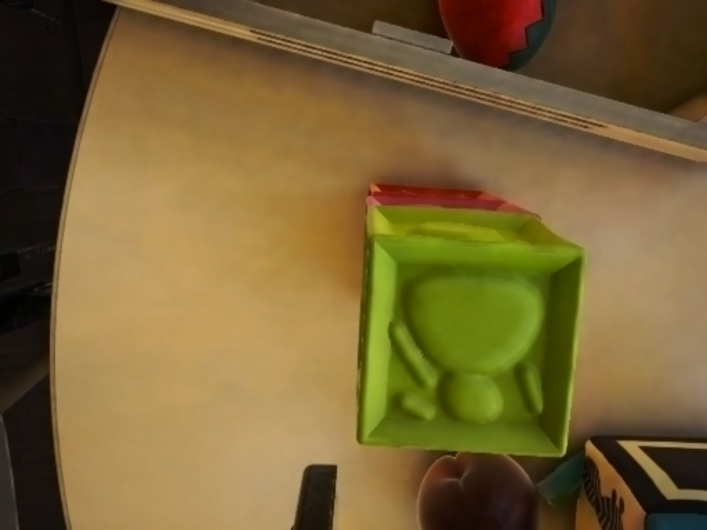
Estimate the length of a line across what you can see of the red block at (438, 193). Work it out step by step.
Actual size: about 5.4 cm
Edge pixels: (368, 189), (499, 197)
Size in pixels = sqrt((499 - 368)^2 + (197 - 189)^2) = 131 px
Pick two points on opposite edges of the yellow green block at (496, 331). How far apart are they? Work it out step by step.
Actual size: about 5.5 cm
Edge pixels: (359, 323), (578, 337)
Size in pixels = sqrt((578 - 359)^2 + (337 - 323)^2) = 219 px
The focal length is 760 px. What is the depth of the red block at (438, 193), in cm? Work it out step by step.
Depth = focal length * actual size / size in pixels = 760 * 5.4 / 131 = 31.3 cm
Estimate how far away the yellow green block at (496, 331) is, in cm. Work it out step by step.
Depth = focal length * actual size / size in pixels = 760 * 5.5 / 219 = 19.1 cm
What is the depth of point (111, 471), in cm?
37.1
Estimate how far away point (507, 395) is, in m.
0.197
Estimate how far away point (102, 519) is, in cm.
37.5
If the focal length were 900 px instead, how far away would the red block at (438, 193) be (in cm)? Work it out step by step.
Depth = focal length * actual size / size in pixels = 900 * 5.4 / 131 = 37.1 cm
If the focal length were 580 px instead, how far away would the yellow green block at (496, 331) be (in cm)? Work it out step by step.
Depth = focal length * actual size / size in pixels = 580 * 5.5 / 219 = 14.6 cm
